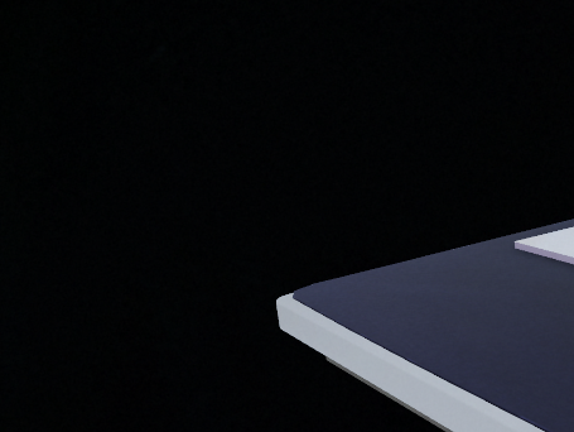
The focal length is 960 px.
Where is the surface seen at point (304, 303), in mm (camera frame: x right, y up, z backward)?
(14, -69, -752)

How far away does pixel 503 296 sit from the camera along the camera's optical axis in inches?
27.30

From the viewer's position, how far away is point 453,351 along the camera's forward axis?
1.953ft

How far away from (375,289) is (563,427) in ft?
1.002

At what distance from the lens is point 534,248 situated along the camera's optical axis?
79.4 centimetres

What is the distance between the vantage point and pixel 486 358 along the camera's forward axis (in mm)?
576

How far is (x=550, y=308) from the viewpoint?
0.649 metres

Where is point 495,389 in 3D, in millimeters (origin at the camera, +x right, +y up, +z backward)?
(116, -97, -526)

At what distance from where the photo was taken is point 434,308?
0.689 meters

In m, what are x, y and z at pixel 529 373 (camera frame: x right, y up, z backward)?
(0.140, -0.090, -0.542)

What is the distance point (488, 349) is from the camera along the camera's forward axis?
590mm

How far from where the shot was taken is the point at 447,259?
0.821 m

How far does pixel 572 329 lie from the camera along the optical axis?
1.979 ft
